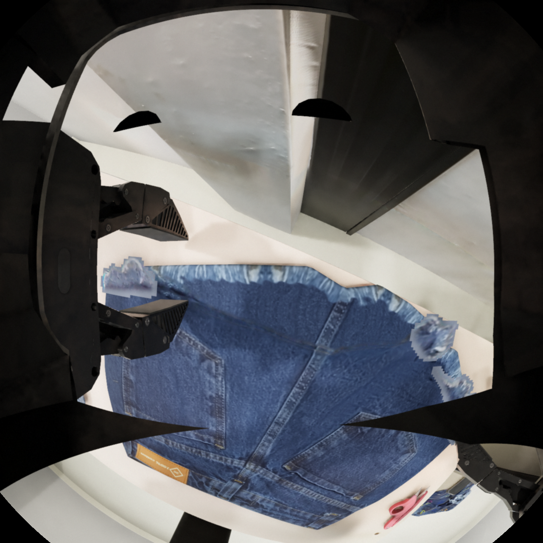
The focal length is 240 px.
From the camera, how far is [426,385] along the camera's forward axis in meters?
0.19

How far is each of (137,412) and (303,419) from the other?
0.19 metres

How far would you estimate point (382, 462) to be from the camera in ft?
0.64

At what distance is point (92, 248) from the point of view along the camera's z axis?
0.213 feet

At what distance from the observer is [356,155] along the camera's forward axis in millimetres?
380

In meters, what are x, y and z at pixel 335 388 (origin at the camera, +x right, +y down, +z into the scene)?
(0.059, 0.109, 0.200)

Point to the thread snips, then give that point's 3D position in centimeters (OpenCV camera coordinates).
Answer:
(410, 505), at (20.3, 34.1, 18.7)

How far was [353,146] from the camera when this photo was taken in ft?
1.18

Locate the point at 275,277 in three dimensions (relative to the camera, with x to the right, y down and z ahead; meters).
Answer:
(0.003, 0.005, 0.205)

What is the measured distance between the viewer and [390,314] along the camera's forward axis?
0.20m

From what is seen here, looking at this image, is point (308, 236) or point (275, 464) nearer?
point (275, 464)

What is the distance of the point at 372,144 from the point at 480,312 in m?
1.13

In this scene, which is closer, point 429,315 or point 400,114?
point 429,315

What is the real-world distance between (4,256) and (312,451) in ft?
0.91

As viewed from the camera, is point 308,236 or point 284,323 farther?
point 308,236

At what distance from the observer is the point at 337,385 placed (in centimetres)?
20.0

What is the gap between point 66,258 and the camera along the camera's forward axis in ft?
0.17

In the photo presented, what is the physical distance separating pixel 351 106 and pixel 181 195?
0.91 meters
